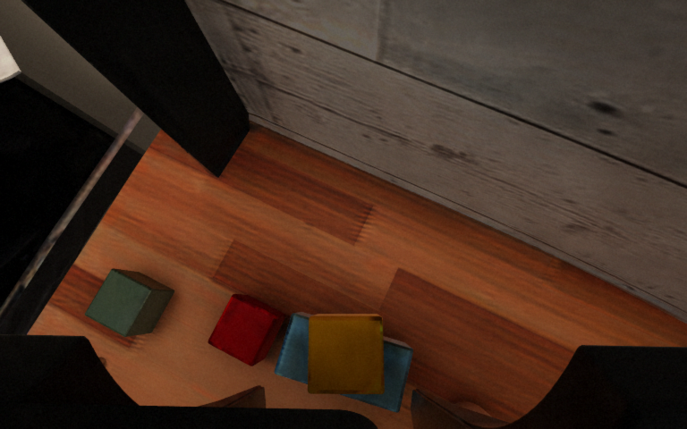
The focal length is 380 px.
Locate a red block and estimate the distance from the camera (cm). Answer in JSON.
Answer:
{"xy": [249, 337], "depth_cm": 20.8}

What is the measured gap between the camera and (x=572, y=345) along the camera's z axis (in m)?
0.229

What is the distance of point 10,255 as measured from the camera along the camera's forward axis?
1.139 ft

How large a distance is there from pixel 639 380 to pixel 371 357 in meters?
0.111

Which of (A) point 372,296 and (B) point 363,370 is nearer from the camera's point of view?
(B) point 363,370

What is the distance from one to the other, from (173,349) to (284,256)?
0.289ft

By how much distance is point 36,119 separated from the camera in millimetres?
373

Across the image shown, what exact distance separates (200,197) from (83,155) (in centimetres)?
28.1

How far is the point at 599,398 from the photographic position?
48 mm

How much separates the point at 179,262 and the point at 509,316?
0.213 m

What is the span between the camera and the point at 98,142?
1.505 ft

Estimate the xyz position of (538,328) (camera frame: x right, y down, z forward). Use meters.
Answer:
(0.119, 0.070, 0.232)

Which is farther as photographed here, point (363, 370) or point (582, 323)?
point (582, 323)

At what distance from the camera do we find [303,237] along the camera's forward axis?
0.250m

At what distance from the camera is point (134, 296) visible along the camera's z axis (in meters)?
0.216

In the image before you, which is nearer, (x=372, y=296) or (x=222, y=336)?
(x=222, y=336)

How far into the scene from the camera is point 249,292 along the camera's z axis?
0.243 m

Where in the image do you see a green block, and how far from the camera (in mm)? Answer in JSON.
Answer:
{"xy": [126, 290], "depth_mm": 217}

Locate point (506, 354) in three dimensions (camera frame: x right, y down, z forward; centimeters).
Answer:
(9.9, 8.5, 22.9)

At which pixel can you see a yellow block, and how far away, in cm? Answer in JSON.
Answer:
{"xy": [344, 360], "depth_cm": 14.8}
